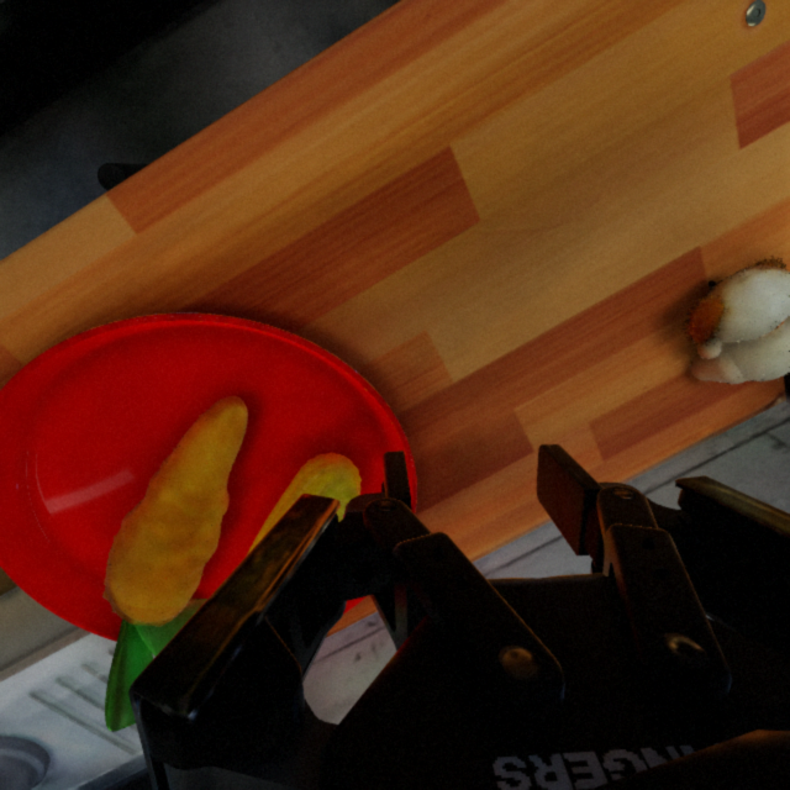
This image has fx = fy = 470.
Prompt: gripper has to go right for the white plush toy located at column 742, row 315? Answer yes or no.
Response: Yes

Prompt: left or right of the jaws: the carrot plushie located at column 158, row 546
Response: Left, I think.

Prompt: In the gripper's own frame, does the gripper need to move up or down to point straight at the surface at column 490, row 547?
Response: For pointing at the surface at column 490, row 547, the required vertical shift in gripper coordinates is down.

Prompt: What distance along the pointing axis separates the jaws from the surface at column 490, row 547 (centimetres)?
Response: Still 7.7 centimetres.

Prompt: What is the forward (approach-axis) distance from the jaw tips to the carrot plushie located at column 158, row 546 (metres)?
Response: 0.009 metres in the pointing direction.

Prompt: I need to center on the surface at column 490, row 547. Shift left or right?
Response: From what I can see, right.

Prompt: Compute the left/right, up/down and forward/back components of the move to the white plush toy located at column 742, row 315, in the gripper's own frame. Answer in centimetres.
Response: It's 11.5 centimetres to the right, 5.2 centimetres up and 3.0 centimetres forward in the gripper's frame.

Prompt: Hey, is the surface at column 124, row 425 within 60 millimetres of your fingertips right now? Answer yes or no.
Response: No

